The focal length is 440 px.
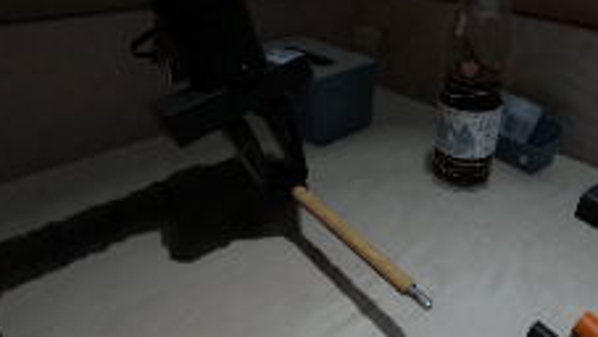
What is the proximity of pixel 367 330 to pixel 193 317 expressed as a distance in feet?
0.407

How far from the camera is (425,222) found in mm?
397

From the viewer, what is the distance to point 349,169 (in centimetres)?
48.9

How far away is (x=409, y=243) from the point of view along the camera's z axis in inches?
14.78

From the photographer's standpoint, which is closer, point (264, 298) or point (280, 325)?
point (280, 325)

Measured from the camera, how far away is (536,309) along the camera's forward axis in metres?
0.298

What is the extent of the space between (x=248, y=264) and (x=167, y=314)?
0.068 metres

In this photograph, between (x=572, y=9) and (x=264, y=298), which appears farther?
(x=572, y=9)

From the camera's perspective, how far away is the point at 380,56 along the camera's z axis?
67.6 cm

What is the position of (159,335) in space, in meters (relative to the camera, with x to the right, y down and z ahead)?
(-0.086, 0.113, 0.326)

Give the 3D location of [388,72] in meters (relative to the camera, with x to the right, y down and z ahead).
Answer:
(0.151, -0.152, 0.674)

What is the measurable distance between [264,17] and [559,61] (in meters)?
0.381

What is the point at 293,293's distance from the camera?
34.3cm

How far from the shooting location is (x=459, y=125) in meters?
0.396

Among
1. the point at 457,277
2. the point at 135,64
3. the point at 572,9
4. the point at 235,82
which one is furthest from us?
the point at 135,64

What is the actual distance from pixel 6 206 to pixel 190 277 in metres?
0.221

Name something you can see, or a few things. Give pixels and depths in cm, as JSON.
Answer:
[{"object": "rod", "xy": [370, 256], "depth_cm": 28.8}]

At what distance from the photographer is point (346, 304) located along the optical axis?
32.7 cm
